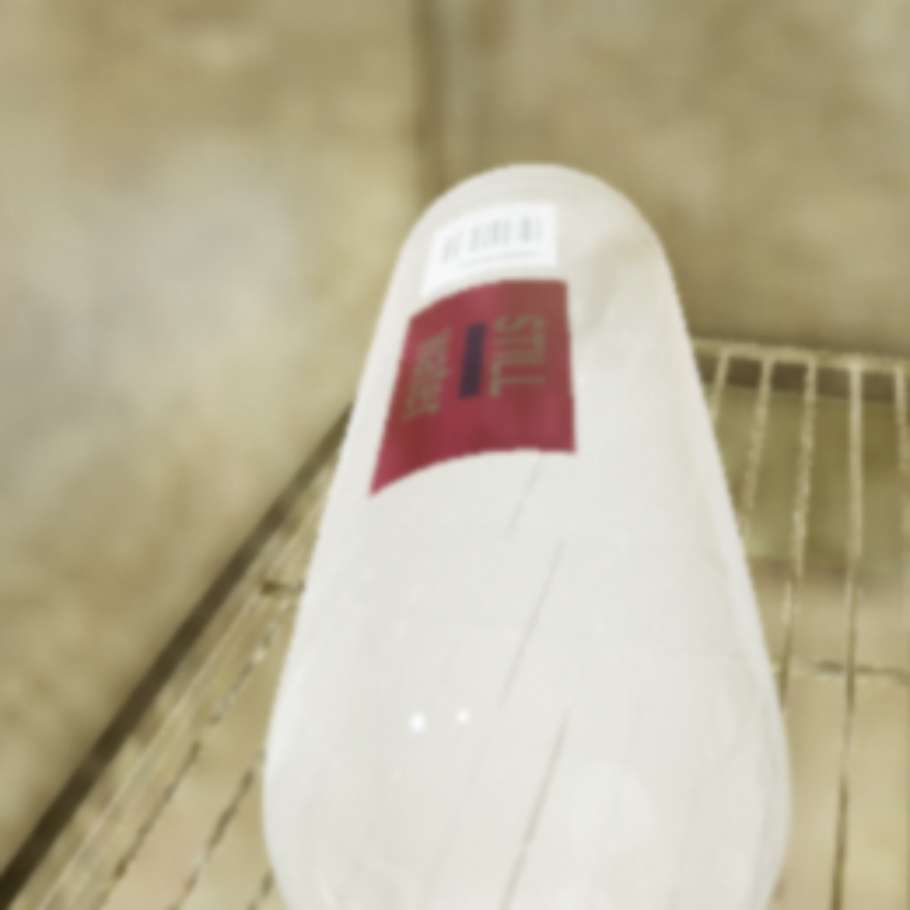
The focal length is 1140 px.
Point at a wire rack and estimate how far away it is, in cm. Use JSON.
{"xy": [883, 677], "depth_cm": 18.5}
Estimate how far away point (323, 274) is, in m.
0.241
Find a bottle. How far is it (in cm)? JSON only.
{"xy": [593, 631], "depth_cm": 10.6}
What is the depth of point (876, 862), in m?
0.288
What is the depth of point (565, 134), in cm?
28.4
